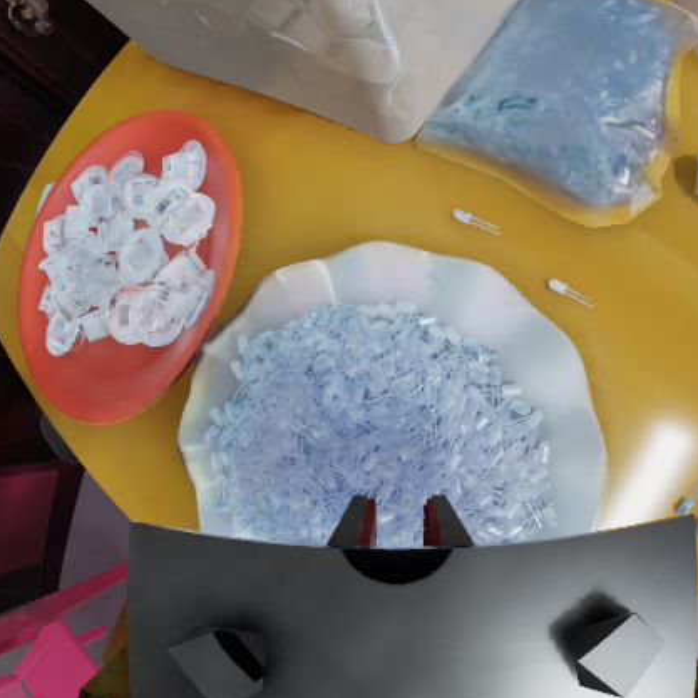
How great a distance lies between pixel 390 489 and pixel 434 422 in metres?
0.032

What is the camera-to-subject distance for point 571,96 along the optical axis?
0.515ft

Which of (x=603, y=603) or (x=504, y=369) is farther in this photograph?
(x=504, y=369)

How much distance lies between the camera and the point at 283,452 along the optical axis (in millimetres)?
178

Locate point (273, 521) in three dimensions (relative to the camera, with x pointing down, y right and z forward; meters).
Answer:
(0.077, -0.035, 0.176)

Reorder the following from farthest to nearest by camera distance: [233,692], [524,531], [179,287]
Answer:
1. [179,287]
2. [524,531]
3. [233,692]

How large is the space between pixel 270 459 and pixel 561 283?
154mm

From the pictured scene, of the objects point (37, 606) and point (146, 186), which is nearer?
point (146, 186)

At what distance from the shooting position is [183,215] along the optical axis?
0.715 ft

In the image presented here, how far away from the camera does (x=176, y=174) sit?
21.3cm

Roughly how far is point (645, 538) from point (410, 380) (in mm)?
154

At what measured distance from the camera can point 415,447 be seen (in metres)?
0.158

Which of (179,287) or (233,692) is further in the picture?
(179,287)

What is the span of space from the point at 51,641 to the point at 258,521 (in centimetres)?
74.2

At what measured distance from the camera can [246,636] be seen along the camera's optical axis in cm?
1.4

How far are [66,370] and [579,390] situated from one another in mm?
297

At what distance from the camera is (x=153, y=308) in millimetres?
221

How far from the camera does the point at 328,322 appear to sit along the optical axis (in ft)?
0.621

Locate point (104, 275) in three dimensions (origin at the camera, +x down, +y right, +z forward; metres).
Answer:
(-0.044, -0.155, 0.231)

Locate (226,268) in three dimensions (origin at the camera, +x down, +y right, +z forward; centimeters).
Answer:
(-3.8, -6.0, 19.5)

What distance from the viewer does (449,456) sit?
0.156 metres

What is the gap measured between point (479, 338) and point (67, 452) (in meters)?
0.715

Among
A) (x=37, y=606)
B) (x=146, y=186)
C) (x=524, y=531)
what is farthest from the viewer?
(x=37, y=606)
